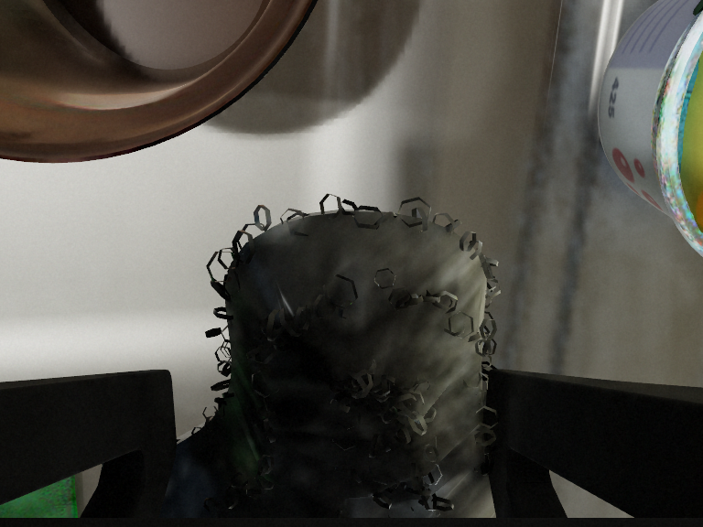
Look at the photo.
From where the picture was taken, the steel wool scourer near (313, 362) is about 7 centimeters away.
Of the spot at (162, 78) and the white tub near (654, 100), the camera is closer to the white tub near (654, 100).
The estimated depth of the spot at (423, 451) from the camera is 8 centimeters.
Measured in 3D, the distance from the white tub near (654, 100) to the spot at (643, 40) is 3 centimeters.
